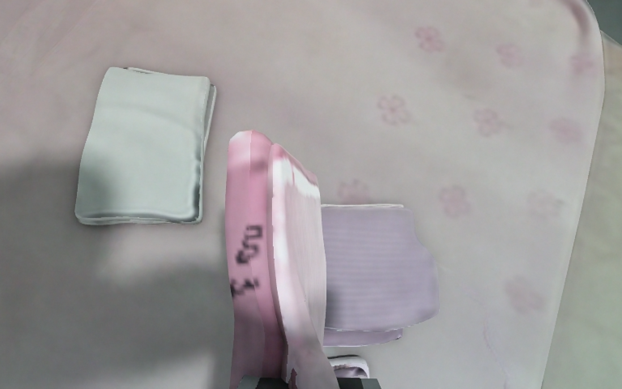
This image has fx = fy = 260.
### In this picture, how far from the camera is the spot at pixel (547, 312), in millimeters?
It's 380 millimeters away.

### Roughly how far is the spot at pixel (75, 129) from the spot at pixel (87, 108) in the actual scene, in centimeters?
About 2.7 centimeters, straight-line.

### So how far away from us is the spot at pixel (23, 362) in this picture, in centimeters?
Somewhere near 24.4 centimeters.

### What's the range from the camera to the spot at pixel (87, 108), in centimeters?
Approximately 29.0 centimeters.

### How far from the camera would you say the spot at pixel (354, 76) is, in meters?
About 0.372 meters from the camera.

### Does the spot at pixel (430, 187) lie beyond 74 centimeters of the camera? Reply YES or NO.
NO

